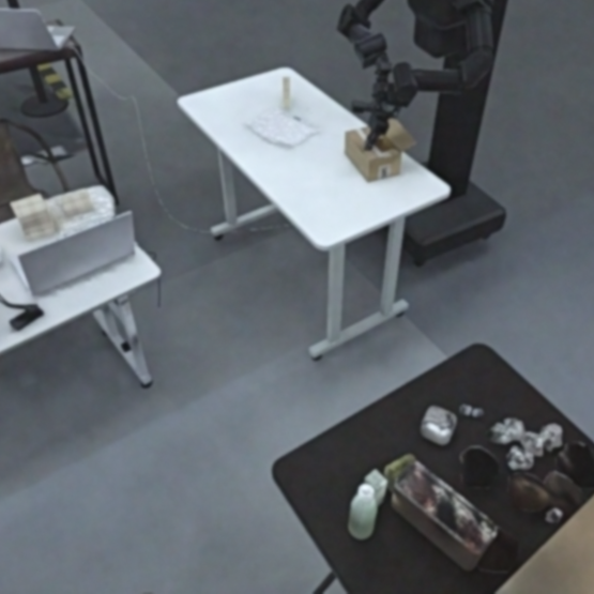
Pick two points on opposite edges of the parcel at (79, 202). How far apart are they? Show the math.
Real size ≈ 10.3 cm
Endpoints: (63, 207), (91, 199)
Size in the image = √((91 − 63)² + (207 − 199)²) = 29 px
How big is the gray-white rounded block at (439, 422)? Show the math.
Real size ≈ 8.7 cm
Endpoints: (431, 440), (445, 409)
Size in the image = √((445 − 431)² + (440 − 409)²) = 34 px
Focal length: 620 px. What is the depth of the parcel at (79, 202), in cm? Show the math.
Distance = focal length × real size / size in the image = 620 × 10.3 / 29 = 220.2 cm
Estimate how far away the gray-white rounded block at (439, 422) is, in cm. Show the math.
Distance = focal length × real size / size in the image = 620 × 8.7 / 34 = 158.6 cm
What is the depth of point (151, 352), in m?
2.723
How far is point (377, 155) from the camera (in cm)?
228.8
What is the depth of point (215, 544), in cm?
212.9
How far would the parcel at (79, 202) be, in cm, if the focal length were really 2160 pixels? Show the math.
Distance = focal length × real size / size in the image = 2160 × 10.3 / 29 = 767.2 cm
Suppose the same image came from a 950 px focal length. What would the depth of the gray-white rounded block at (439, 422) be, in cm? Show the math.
Distance = focal length × real size / size in the image = 950 × 8.7 / 34 = 243.1 cm
